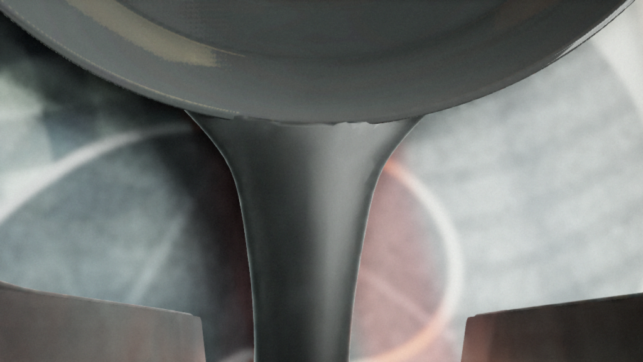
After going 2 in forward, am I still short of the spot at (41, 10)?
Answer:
No
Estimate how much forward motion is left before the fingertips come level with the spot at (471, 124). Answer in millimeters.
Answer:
39 mm
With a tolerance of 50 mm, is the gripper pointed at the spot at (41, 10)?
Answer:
No
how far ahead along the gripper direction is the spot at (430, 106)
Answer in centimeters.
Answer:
2.0 cm
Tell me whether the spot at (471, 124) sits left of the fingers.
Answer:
No
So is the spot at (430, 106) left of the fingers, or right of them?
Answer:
Right
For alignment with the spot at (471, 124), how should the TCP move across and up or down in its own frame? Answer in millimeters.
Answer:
Right: 28 mm, up: 21 mm
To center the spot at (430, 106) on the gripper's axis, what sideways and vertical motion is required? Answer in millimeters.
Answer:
Right: 16 mm, up: 33 mm
